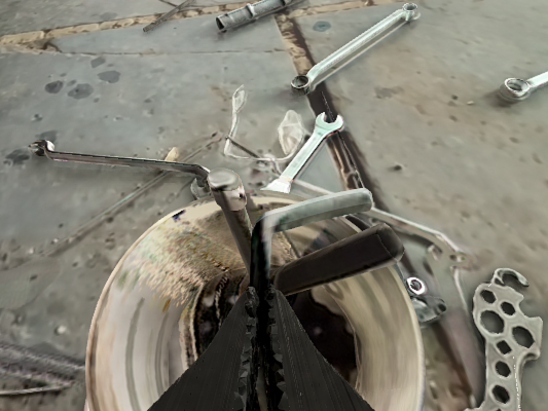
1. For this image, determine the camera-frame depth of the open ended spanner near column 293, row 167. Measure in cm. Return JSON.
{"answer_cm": 33.9}
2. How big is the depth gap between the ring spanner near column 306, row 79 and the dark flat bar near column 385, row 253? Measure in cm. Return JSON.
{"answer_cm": 27.5}
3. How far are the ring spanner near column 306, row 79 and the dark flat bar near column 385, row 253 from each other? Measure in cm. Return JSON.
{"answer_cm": 32.3}
